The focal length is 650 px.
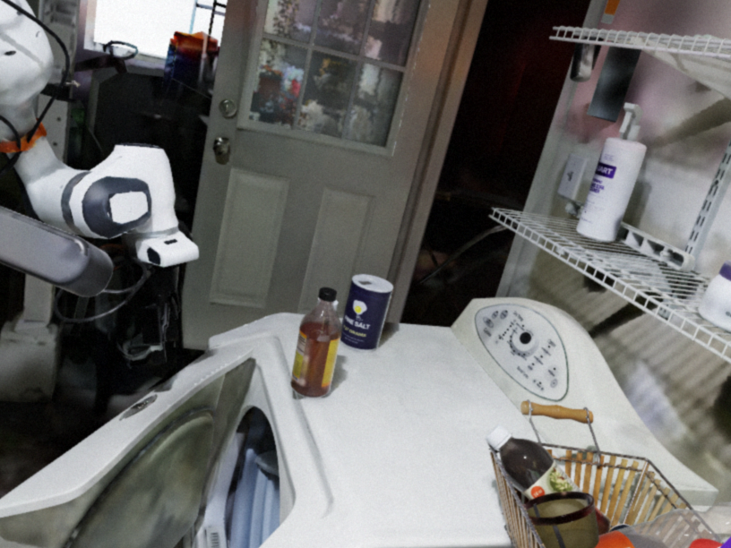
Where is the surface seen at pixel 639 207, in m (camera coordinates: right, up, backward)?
(0.618, 0.151, -1.480)

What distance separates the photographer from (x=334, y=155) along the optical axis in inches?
97.64

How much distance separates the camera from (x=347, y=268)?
8.746 ft

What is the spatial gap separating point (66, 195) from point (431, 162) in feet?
6.13

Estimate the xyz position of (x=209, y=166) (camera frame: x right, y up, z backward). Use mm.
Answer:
(-580, 400, -2398)

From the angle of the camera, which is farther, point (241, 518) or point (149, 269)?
point (241, 518)

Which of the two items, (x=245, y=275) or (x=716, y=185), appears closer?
(x=716, y=185)

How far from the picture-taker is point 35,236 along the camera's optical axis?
1.180 ft

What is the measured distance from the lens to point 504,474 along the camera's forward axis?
0.83 metres

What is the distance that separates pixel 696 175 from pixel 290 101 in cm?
146.6

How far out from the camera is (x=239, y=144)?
94.59 inches

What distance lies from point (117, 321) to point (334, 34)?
143.0 cm

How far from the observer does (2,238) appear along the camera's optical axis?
361 mm

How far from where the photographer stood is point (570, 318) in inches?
51.55

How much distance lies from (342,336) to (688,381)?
70.2cm

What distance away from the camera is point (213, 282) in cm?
256.1

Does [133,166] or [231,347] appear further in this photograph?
[231,347]
